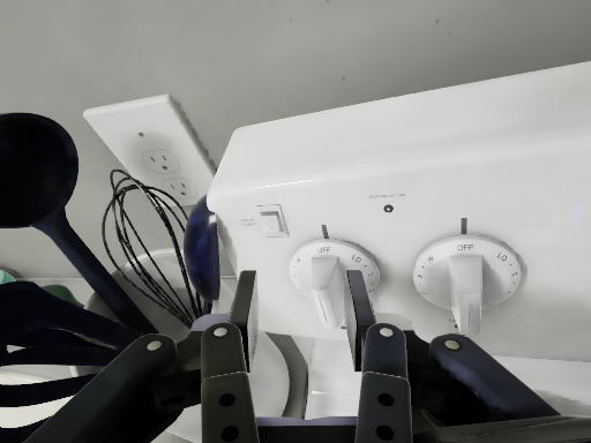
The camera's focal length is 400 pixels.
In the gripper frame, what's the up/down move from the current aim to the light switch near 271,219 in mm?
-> 6 mm up
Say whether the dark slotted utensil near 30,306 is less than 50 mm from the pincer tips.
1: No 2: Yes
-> 1: No
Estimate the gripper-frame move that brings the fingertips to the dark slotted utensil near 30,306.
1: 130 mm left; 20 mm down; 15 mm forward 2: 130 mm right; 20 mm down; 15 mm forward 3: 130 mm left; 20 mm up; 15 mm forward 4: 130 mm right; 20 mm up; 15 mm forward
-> 1: 130 mm left; 20 mm down; 15 mm forward
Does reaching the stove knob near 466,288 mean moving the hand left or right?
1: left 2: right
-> 2: right
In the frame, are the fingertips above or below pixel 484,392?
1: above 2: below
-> 1: above
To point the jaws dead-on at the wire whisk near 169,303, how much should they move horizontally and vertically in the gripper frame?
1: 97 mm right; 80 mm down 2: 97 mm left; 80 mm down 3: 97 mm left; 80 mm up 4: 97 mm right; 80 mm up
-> 2: 97 mm left; 80 mm down
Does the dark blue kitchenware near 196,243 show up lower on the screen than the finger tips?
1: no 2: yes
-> 1: no
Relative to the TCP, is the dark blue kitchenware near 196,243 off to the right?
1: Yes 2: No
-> 2: No
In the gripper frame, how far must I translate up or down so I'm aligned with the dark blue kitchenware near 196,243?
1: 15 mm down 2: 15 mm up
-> 1: 15 mm down
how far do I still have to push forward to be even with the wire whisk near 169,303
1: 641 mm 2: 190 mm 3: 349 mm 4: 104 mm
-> 4: 104 mm
